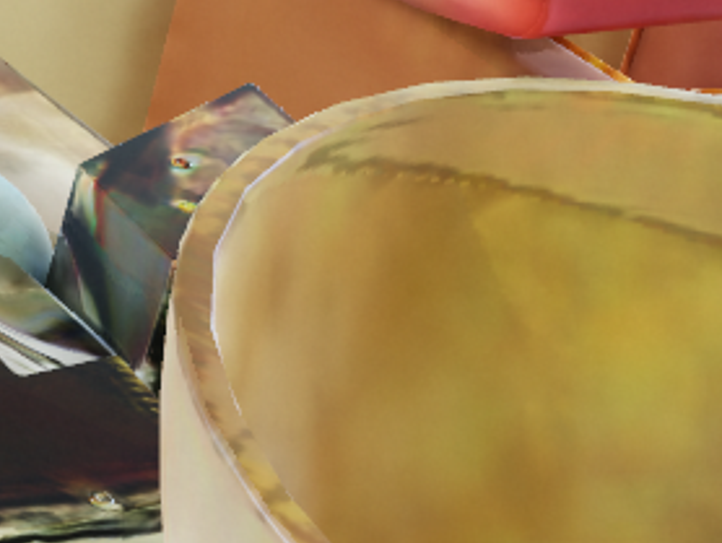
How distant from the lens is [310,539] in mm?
393

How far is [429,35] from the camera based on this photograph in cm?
232.0

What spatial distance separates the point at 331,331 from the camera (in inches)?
21.17

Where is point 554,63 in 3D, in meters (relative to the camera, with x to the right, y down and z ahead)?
(0.160, -0.172, 2.290)

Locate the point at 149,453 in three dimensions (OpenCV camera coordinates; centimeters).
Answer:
(-4.5, 3.8, 58.1)

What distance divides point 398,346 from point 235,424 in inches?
5.71

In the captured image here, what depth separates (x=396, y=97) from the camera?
0.539 metres

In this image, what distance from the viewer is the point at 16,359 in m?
0.641

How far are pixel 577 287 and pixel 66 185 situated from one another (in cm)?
22.6

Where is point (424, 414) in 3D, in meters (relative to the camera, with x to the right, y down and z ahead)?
(0.013, 0.029, 0.565)

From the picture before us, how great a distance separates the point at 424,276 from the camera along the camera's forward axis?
559 mm

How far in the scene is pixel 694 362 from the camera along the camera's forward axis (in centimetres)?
59.9

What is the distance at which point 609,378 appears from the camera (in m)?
0.592

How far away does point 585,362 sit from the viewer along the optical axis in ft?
1.934
